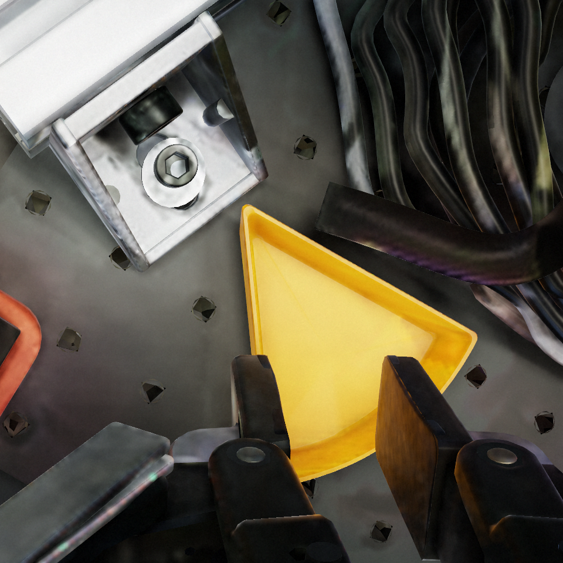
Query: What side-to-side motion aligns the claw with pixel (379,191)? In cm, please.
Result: Right 2.6cm
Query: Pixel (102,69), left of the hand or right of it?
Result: Left
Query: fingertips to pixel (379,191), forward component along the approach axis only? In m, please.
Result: 0.075m
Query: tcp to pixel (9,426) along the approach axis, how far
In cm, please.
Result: 4.5cm
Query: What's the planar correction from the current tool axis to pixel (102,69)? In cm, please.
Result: Left 4.5cm / up 6.3cm
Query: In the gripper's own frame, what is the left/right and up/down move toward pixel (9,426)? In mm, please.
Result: Left 74mm / down 30mm
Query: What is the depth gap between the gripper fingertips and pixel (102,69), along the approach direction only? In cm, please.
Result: 2.8cm
